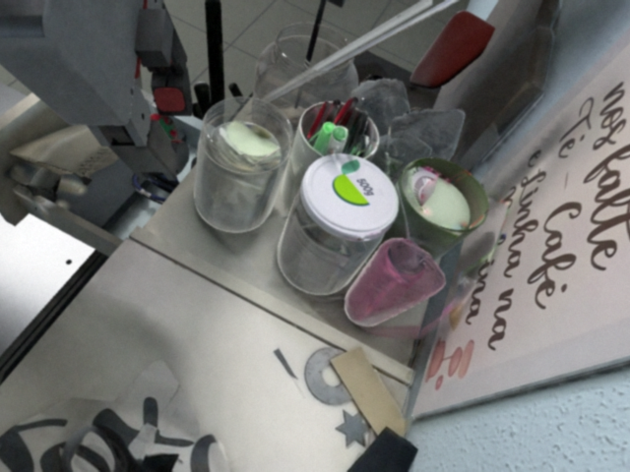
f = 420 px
The distance of the grey ring at <322, 390> from the grey star at <351, 430> is about 0.040 metres.
The camera sees the grey star at <351, 430> at a depth of 0.361 metres.
The camera sees the white jar lid at <329, 185> at a depth of 0.346 metres.
The range from the camera to the spot at <101, 414> is 0.316 metres.
The estimated distance from the spot at <101, 414> to the clear jar at <220, 187> is 0.208 metres.
The range from the camera to the clear jar at <220, 187> is 0.377 metres.
